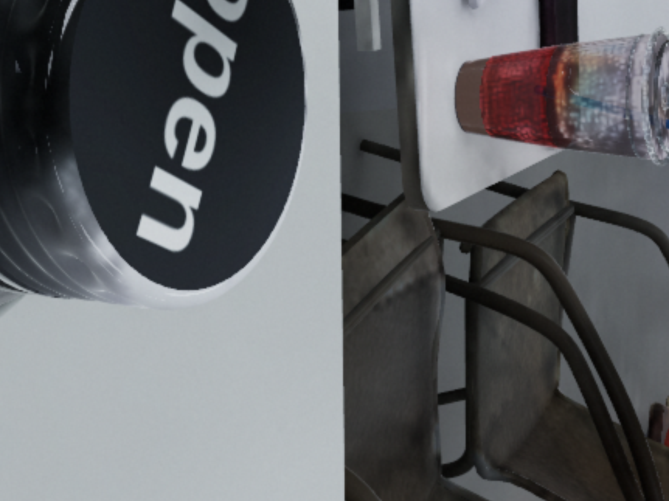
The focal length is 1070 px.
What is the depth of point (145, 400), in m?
0.362
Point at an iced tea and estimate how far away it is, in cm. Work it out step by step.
Location: (623, 78)
Edge pixels: (618, 37), (623, 156)
Size in the image = sqrt((623 - 618)^2 + (156 - 37)^2) = 119 px
Actual size ≈ 8.7 cm
Distance from the camera = focal length * actual size / size in the image = 1070 * 8.7 / 119 = 78.2 cm
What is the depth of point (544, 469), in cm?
171.7
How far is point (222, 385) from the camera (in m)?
0.400
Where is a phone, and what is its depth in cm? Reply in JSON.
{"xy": [559, 27], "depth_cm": 100.4}
